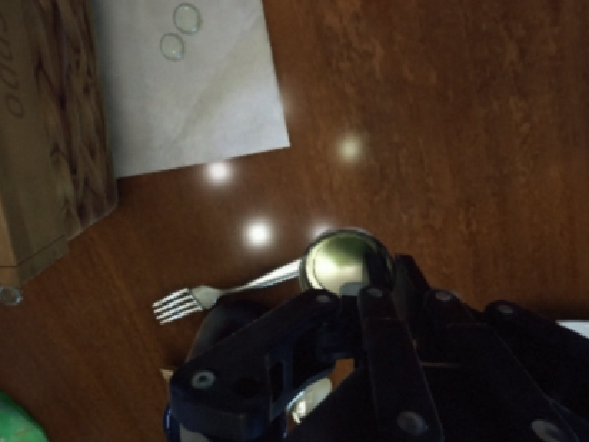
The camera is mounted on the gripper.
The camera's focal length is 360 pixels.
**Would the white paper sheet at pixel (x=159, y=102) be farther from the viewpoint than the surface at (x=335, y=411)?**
Yes.

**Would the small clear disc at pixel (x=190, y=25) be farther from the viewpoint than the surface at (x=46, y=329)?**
No.

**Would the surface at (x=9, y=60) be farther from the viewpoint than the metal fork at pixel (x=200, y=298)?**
No.

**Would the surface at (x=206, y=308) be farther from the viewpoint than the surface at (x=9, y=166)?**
Yes.

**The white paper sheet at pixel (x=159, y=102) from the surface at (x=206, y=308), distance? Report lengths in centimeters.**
Approx. 17.3 cm.

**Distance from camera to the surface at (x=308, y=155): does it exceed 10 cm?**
Yes.

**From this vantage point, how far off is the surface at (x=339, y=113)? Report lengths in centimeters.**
Approx. 27.0 cm.

